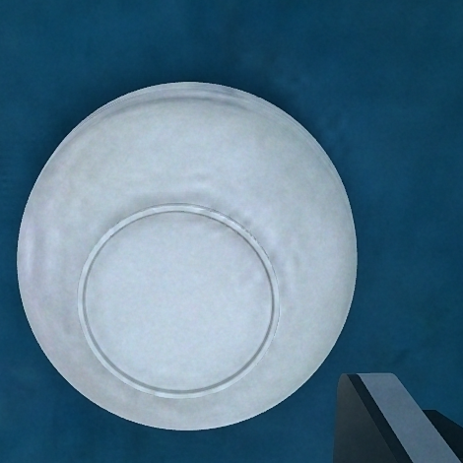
- left-right and up-down from the tool axis to pixel (73, 170) (inches; count right and up as positive): (-1, 1)
- pixel (1, 210) in-plane end effector correction (inches; count right and up as positive): (-2, 0)
- pixel (1, 210) camera range (inches): 8
- pixel (73, 170) offset from fingertips along pointing direction (inches): 3
